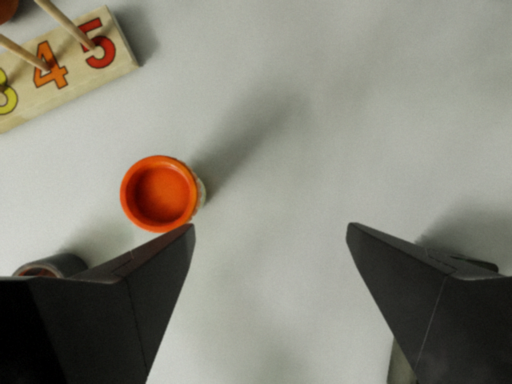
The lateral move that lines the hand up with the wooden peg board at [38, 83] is 18 cm to the left.
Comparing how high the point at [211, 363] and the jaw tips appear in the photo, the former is lower.
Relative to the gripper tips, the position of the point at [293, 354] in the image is lower.
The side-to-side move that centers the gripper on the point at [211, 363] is 5 cm to the left.
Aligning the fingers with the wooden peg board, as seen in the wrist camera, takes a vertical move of 8 cm up.
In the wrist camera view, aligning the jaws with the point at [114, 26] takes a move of 12 cm to the left and 12 cm up.
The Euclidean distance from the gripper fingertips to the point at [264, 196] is 9 cm.
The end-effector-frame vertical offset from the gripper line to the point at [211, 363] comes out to 15 cm down.
